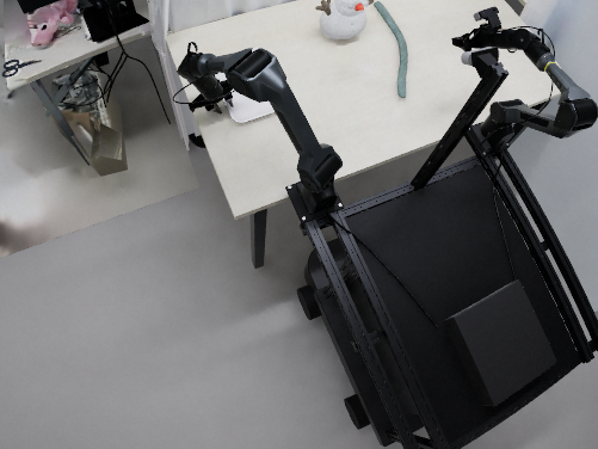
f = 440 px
How far back from the plush snowman at (333,17) is the spot at pixel (127,271) along the optical axis?
Seen from the camera, the spot at pixel (127,271) lies further off than the plush snowman at (333,17) by about 0.49m.
How far back from the green scarf at (402,84) is the spot at pixel (54,142) along the optical axis?
Seen from the camera, the spot at pixel (54,142) lies further off than the green scarf at (402,84) by about 0.64m.
How far back from the spot at pixel (421,357) is the spot at pixel (49,276) along the optical axis?
Seen from the camera, the spot at pixel (49,276) lies further off than the spot at pixel (421,357) by about 0.69m.
What's the spatial distance between the green scarf at (402,84) and the spot at pixel (356,436)?
Taking depth into account, the green scarf at (402,84) and the spot at pixel (356,436) are 1.36m apart.
Distance of the spot at pixel (356,436) from the lens?
The spot at pixel (356,436) has a depth from the camera of 1.66m.
Depth estimate for the spot at pixel (315,282), please.
From the viewpoint of this photo, the spot at pixel (315,282) is 1.68m away.
